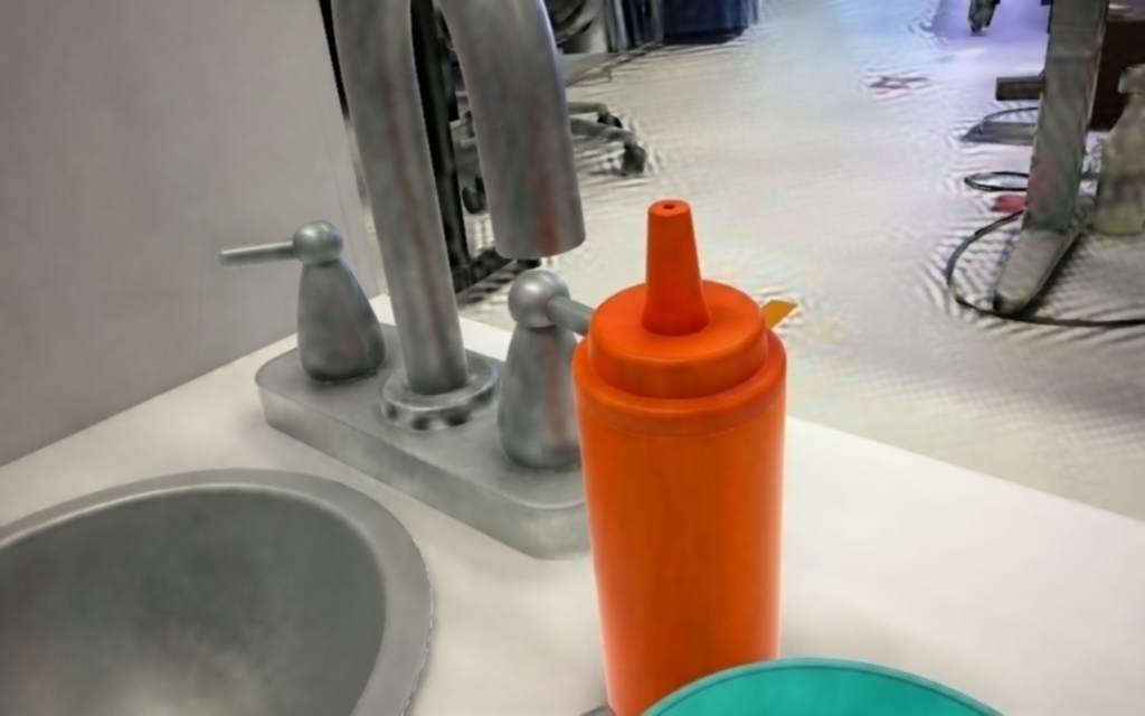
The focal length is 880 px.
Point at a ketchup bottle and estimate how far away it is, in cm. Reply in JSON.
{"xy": [719, 545], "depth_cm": 14.4}
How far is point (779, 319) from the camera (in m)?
1.379
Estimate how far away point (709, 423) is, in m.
0.131
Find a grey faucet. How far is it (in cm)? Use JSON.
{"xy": [381, 30], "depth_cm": 22.2}
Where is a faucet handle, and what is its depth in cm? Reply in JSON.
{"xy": [360, 348], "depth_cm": 30.0}
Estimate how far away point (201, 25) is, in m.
0.322
